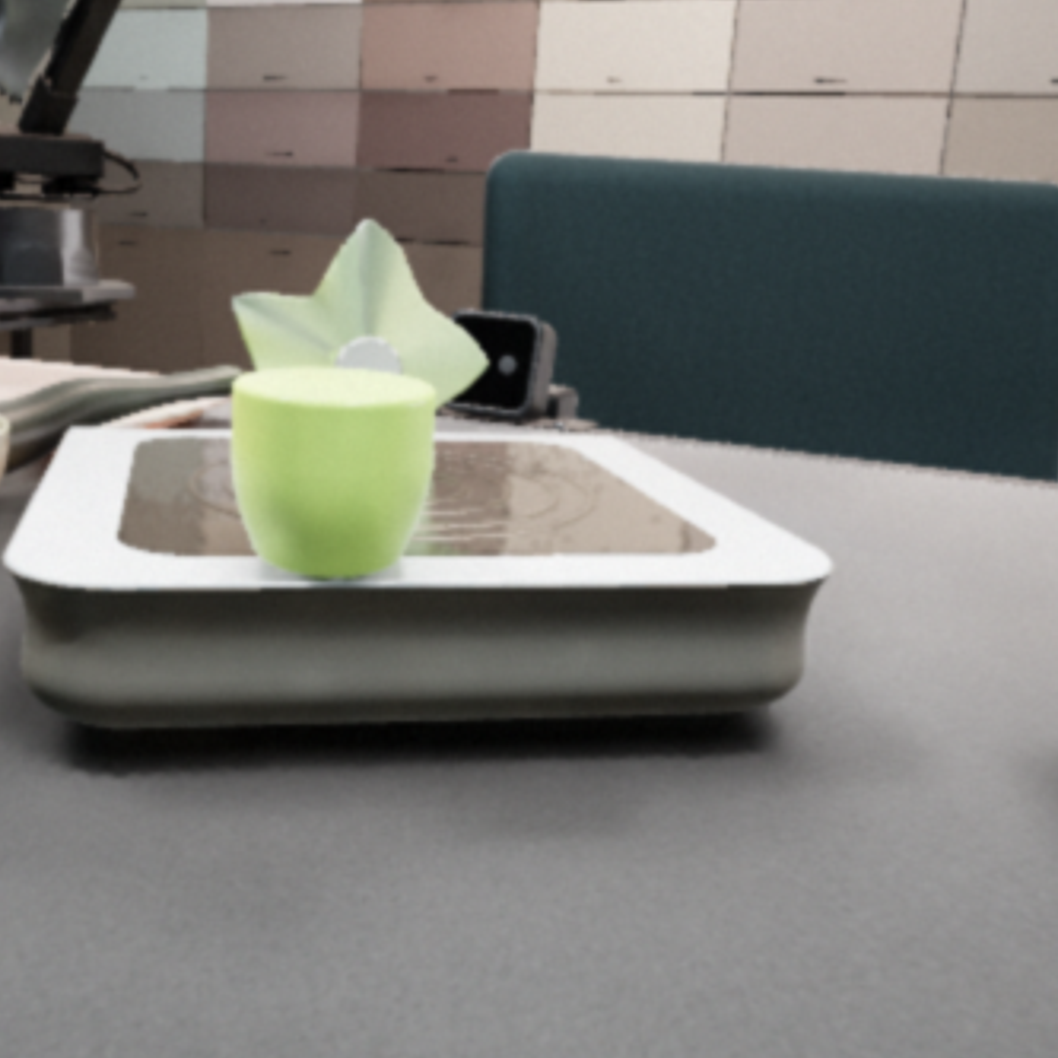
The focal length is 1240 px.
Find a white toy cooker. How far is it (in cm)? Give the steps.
Pixel: (166, 595)
Edge pixels: (15, 578), (826, 578)
Apparent size = 826 − 15 = 811 px
Physical size ≈ 13.7 cm
Distance from the camera = focal length × physical size / apparent size = 1240 × 13.7 / 811 = 20.9 cm
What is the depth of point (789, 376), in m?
0.996
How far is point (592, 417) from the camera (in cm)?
97.0
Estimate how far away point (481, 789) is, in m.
0.209
